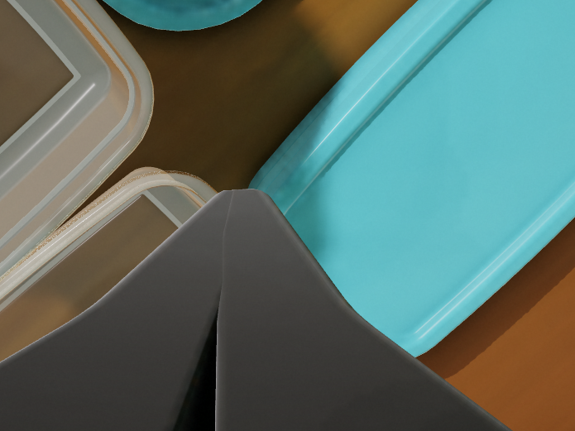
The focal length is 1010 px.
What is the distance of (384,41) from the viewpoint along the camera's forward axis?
0.943ft

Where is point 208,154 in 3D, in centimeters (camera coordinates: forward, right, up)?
(28.9, -2.2, 1.7)

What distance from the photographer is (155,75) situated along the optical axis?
27.8 cm

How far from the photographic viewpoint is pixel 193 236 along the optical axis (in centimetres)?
7.0

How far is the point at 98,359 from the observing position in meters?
0.047

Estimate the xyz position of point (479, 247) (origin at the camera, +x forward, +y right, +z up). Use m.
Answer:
(0.300, 0.057, -0.010)

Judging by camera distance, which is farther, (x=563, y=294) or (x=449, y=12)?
(x=563, y=294)

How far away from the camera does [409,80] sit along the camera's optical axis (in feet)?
0.912

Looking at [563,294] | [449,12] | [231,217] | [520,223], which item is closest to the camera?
[231,217]

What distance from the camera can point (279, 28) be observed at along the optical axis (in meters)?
0.283

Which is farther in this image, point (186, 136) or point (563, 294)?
point (563, 294)

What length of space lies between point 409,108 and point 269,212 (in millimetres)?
208

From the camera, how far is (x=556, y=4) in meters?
0.283

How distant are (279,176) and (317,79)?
3.2 centimetres

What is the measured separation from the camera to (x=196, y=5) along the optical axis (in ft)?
0.885

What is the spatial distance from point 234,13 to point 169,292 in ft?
0.723

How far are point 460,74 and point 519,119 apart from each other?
0.078 feet
